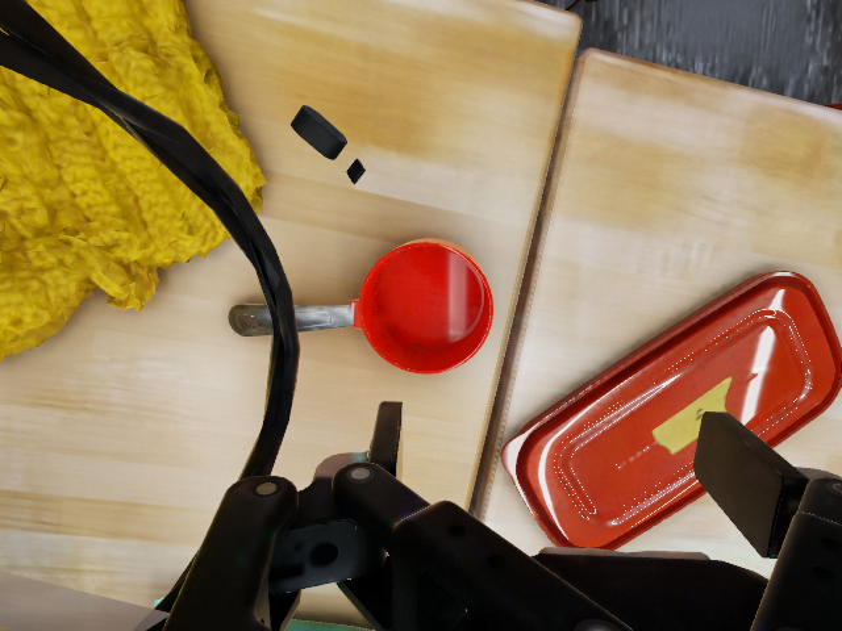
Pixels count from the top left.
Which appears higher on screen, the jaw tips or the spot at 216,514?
The jaw tips are higher in the image.
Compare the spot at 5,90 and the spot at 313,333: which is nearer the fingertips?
It would be the spot at 313,333.
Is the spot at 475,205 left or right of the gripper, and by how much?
Best guess: 1.1 cm left.
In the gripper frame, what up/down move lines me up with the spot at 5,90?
Shift 11.2 cm up.
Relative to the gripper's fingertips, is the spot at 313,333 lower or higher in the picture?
The spot at 313,333 is higher in the picture.
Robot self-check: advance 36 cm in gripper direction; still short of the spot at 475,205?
no
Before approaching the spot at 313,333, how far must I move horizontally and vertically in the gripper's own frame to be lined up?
Move 10.8 cm left and 1.8 cm down.
